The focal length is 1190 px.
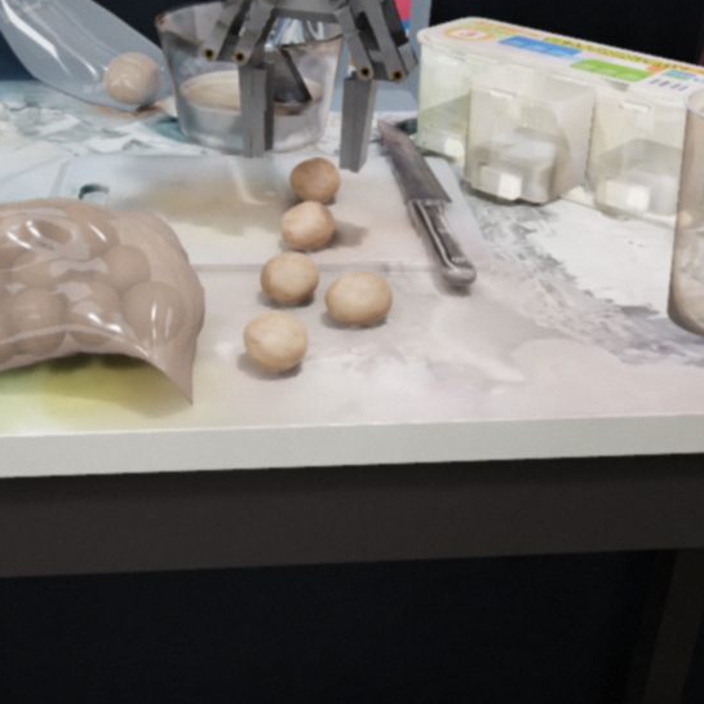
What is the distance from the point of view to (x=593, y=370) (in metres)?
0.663

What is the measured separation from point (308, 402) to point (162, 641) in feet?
2.998

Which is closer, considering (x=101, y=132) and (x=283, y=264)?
(x=283, y=264)

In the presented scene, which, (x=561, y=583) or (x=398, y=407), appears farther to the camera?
(x=561, y=583)

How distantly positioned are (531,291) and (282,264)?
0.160 metres

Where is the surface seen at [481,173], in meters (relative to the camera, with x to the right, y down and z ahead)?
(0.093, -0.129, 0.869)

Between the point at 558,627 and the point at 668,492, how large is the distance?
883 mm

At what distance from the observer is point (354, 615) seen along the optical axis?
1.465 metres

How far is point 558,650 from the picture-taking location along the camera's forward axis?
1.541 metres

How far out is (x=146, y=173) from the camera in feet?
2.874

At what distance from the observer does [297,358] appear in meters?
0.633

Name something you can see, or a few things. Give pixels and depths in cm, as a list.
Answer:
- kitchen knife [446,252]: 74.4 cm
- brown ball [302,224]: 75.3 cm
- tan ball [288,337]: 62.4 cm
- clear bag [32,14]: 96.6 cm

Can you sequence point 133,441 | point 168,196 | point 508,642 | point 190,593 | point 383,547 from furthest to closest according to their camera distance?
point 508,642
point 190,593
point 168,196
point 383,547
point 133,441

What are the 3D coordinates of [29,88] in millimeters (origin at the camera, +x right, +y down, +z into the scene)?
(-291, -237, 1066)

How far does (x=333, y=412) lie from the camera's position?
24.04 inches

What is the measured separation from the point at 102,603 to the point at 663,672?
2.281 feet

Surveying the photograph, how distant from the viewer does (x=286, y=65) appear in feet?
2.799

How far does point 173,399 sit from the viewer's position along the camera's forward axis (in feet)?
2.014
